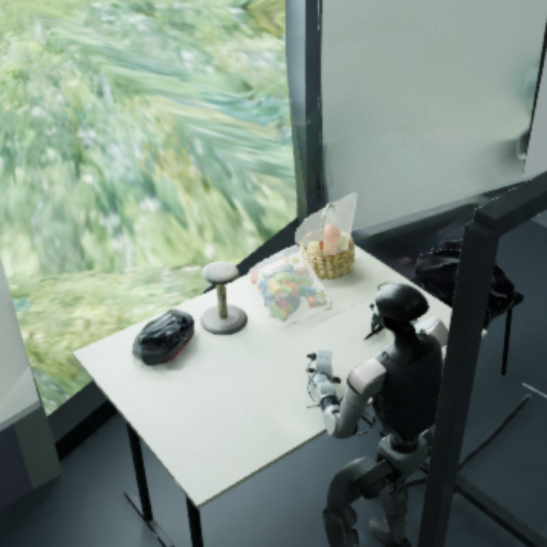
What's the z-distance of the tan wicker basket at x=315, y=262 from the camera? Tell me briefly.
About 2.97 m.
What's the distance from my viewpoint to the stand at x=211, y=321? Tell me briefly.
It's roughly 2.78 m from the lens.
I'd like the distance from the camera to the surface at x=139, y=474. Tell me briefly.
Close to 2.85 m.
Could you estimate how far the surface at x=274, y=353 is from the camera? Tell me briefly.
The depth is 2.66 m.
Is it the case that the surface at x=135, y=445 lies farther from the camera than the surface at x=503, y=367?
no
